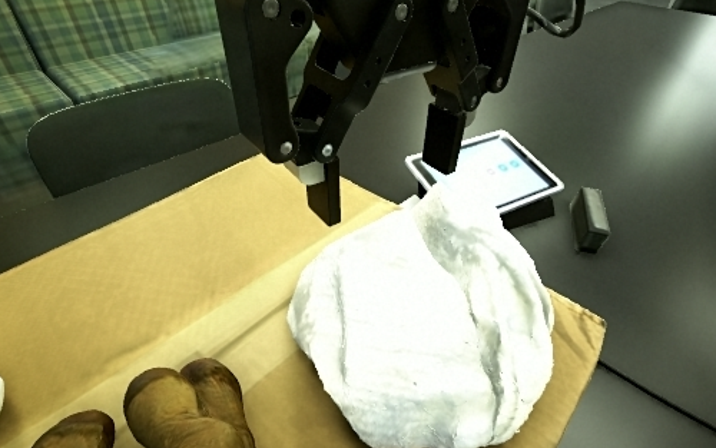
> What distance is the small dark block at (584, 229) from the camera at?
707 mm.
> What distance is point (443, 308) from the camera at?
233 mm.
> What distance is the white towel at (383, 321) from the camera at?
227 mm.
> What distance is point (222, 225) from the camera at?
340 mm.
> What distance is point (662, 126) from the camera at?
1108 mm.
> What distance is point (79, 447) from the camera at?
176 mm.
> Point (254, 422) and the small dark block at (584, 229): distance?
674 mm.
